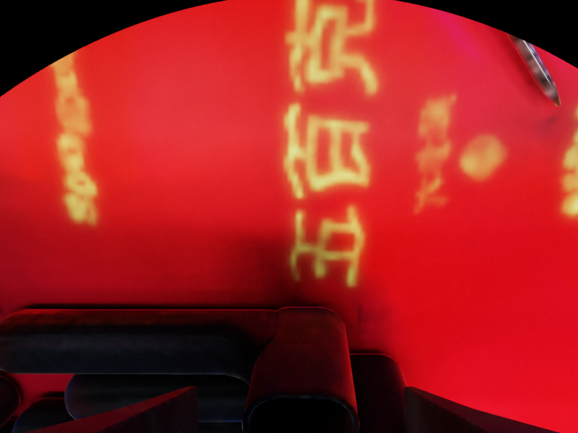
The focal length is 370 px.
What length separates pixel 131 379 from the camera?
14.5cm

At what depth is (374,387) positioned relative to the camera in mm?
132

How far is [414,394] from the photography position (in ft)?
0.331

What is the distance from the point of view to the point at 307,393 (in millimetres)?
102

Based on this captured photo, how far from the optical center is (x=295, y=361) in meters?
0.114

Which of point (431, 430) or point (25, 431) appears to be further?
point (25, 431)

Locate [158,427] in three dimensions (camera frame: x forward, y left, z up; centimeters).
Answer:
(8.9, 3.0, -4.9)

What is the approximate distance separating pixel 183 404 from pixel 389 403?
68 mm

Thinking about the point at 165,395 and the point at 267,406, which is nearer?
the point at 165,395

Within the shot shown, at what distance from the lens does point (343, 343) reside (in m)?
0.129

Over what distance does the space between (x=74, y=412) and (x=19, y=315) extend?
4.3 cm

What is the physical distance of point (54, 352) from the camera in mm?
140

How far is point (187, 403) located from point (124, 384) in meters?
0.051

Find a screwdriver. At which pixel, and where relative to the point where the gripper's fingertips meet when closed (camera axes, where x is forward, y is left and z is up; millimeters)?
(529, 50), offset (-8, -69, 109)

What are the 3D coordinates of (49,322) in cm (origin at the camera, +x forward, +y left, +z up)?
(14.2, 8.8, -3.9)

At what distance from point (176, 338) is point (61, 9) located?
0.135 metres

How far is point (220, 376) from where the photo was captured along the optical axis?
143 mm
